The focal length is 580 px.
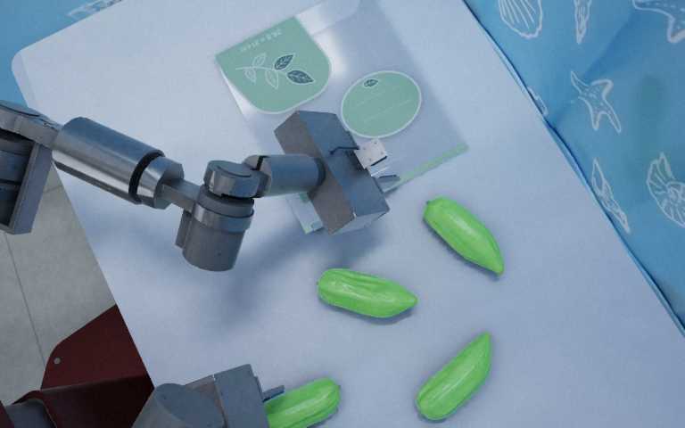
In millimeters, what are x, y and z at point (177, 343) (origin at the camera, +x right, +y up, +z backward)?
(-227, -178, -800)

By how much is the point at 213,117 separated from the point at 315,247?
249 millimetres

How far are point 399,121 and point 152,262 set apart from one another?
40.6cm

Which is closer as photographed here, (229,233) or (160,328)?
(229,233)

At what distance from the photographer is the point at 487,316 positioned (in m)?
0.793

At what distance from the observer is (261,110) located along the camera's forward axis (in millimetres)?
863

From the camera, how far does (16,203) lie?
1.979 ft

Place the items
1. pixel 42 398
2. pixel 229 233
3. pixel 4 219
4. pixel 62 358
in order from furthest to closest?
pixel 62 358 > pixel 42 398 > pixel 4 219 > pixel 229 233

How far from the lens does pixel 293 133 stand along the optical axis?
67.9 cm

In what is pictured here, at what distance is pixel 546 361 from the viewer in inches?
30.63

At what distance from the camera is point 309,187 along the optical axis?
0.640 metres

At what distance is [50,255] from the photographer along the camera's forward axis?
1.592m

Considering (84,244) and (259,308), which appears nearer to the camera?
(259,308)

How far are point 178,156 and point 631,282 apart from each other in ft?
2.169

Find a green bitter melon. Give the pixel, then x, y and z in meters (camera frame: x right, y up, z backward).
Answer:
(446, 388), at (0.130, -0.218, -0.729)

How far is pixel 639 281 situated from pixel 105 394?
750 millimetres

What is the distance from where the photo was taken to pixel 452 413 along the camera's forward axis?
768 mm

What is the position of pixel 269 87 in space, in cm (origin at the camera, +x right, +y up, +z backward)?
(-10.8, 18.8, -86.9)
